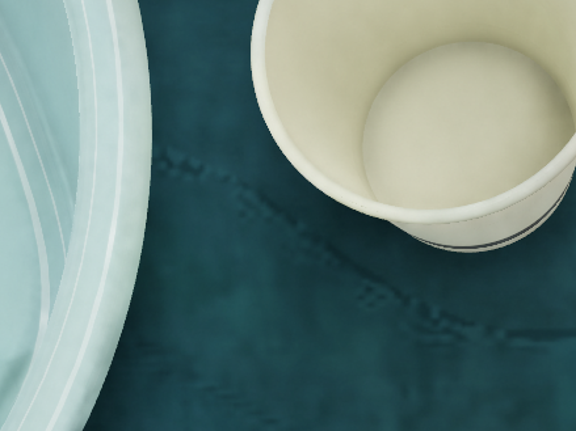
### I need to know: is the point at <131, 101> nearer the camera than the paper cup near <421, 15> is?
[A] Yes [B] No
[A] Yes

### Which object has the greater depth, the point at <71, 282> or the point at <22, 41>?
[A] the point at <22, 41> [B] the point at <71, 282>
[A] the point at <22, 41>

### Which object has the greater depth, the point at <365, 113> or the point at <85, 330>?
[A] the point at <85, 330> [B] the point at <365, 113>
[B] the point at <365, 113>

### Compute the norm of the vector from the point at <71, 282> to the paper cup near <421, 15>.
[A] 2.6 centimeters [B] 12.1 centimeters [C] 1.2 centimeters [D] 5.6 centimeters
[B] 12.1 centimeters

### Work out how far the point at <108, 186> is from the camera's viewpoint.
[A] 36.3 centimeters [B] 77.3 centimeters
[A] 36.3 centimeters

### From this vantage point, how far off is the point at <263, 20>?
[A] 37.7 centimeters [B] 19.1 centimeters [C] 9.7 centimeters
[A] 37.7 centimeters

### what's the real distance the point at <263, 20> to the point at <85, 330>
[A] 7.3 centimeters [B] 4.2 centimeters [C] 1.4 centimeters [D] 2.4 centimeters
[A] 7.3 centimeters

